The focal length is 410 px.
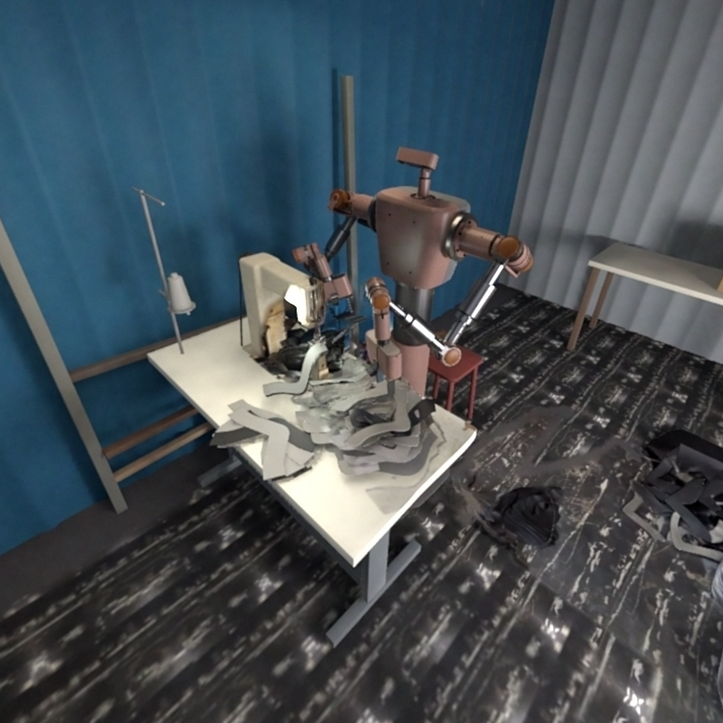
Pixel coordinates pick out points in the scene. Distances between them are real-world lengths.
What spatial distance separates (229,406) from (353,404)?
442 mm

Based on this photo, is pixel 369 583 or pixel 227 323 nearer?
pixel 369 583

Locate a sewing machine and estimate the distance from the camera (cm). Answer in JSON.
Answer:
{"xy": [266, 318], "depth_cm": 161.1}

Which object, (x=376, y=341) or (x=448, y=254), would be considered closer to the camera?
(x=376, y=341)

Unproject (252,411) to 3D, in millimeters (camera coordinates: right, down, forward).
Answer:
(-363, 160, 1453)

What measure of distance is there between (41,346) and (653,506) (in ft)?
8.788

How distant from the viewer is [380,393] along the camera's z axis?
1358 millimetres

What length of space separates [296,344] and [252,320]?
0.641ft

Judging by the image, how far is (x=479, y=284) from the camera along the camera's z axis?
1.195 metres

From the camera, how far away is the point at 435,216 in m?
1.271

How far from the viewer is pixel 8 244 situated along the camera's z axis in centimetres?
130.3

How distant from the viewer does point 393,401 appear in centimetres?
137.1

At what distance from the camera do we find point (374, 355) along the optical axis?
1.172 meters

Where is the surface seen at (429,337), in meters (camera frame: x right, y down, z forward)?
(0.198, -0.074, 1.160)

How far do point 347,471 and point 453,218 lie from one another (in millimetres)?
857

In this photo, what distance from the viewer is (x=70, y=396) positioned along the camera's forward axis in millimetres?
1631

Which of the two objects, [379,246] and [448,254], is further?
[379,246]

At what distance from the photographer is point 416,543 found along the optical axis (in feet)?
5.989
